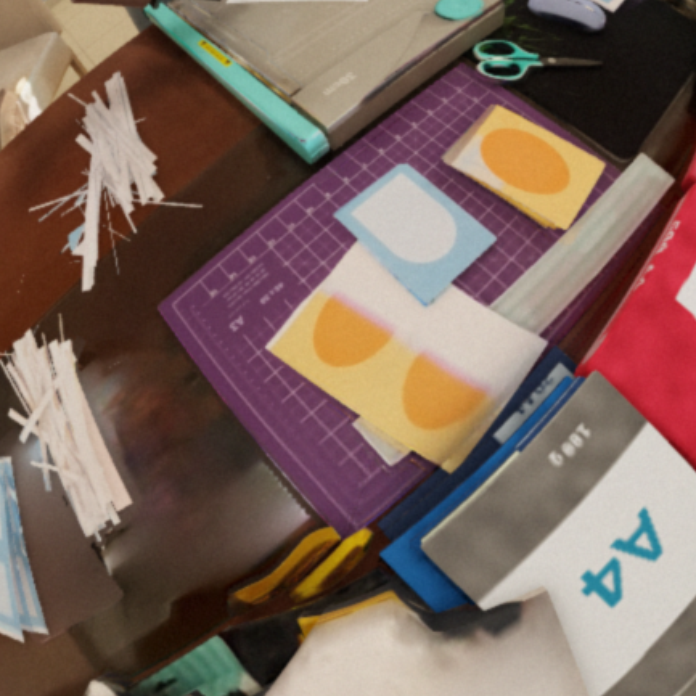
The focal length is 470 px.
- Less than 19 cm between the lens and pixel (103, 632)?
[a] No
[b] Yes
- [a] No
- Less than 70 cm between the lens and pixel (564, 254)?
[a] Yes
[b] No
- [a] Yes
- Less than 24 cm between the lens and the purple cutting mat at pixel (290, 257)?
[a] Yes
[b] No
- [b] No
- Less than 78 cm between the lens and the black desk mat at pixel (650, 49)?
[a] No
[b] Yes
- [b] Yes
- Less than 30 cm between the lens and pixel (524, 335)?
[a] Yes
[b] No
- [b] No
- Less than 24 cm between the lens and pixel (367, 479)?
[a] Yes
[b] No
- [b] No
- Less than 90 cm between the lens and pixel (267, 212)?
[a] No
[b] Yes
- [b] Yes
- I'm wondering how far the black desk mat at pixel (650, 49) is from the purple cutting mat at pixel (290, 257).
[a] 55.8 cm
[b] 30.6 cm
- [a] 55.8 cm
